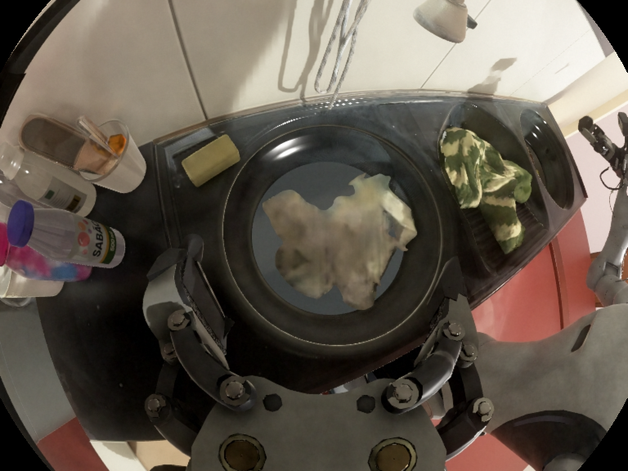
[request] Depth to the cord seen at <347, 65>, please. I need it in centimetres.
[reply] roughly 29 centimetres
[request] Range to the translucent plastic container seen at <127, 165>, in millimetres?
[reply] roughly 271 millimetres
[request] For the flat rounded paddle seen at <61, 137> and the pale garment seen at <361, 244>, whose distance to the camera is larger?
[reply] the pale garment
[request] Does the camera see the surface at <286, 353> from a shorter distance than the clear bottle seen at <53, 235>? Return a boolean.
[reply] false
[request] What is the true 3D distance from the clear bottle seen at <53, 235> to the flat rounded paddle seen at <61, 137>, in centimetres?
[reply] roughly 16 centimetres
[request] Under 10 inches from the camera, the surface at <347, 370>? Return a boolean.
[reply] false
